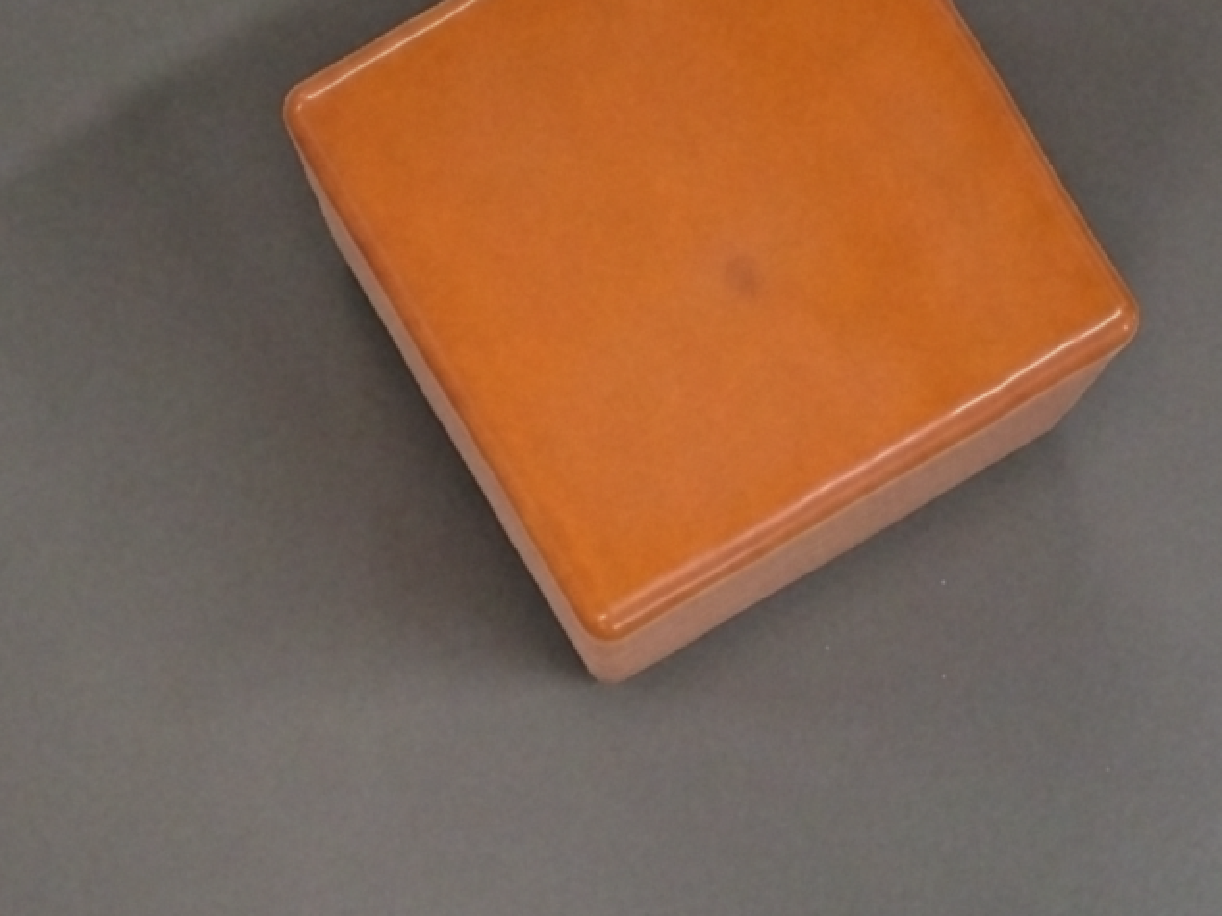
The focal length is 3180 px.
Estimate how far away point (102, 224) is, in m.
0.292
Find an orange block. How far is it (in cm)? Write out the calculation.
Location: (743, 293)
Edge pixels: (429, 402), (992, 68)
Size in the image = √((992 - 429)² + (402 - 68)²) = 655 px
Real size ≈ 5.0 cm
Distance = focal length × real size / size in the image = 3180 × 5.0 / 655 = 24.3 cm
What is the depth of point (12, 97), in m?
0.293
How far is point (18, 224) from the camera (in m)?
0.292
